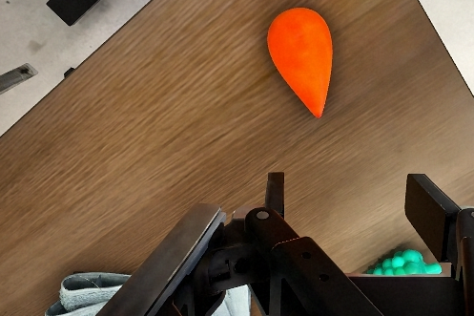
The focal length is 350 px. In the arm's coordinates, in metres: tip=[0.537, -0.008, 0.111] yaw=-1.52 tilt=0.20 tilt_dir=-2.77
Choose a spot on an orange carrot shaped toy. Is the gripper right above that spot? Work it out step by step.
Orange carrot shaped toy: pixel (312, 54)
Going straight down, the gripper lands at: (315, 114)
Offset right in the image: about -0.007 m
Offset up in the image: about 0.046 m
Image right, in the arm's axes = (cos(yaw), sin(yaw)) = (cos(-1.52), sin(-1.52)) = (0.051, -0.999)
Image up, in the arm's axes = (-sin(yaw), cos(yaw)) = (0.999, 0.051)
Move = offset right * image right + offset up * image up = -0.007 * (0.051, -0.999) + 0.046 * (0.999, 0.051) = (0.046, 0.009) m
Goal = tip + move = (0.537, -0.008) + (0.046, 0.009) = (0.583, 0.001) m
Length of the move = sqrt(0.046^2 + 0.009^2) = 0.047 m
Lined up (within 0.02 m)? 0.047 >= 0.02, so no
